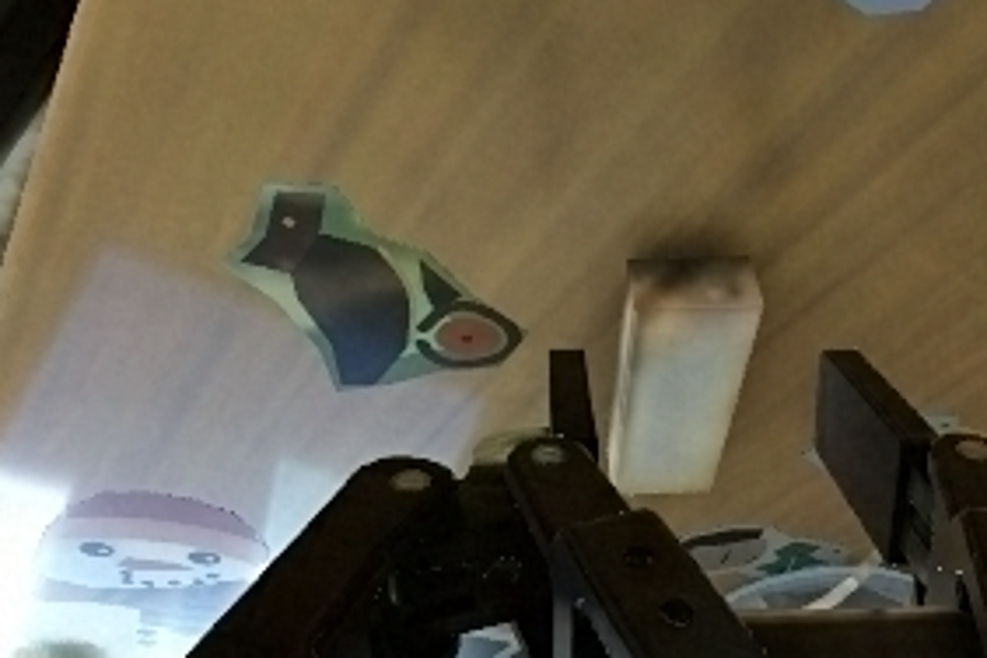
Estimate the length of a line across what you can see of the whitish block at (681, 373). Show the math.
Actual size ≈ 2.8 cm
Edge pixels: (616, 367), (741, 380)
Size in pixels = √((741 − 616)² + (380 − 367)²) = 126 px
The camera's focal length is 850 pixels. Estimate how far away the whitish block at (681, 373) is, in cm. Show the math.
Distance from the camera = focal length × actual size / size in pixels = 850 × 2.8 / 126 = 18.9 cm
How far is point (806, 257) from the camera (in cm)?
18.2
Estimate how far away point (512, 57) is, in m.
0.14
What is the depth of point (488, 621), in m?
0.11
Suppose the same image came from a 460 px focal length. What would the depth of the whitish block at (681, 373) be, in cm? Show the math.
Distance from the camera = focal length × actual size / size in pixels = 460 × 2.8 / 126 = 10.2 cm
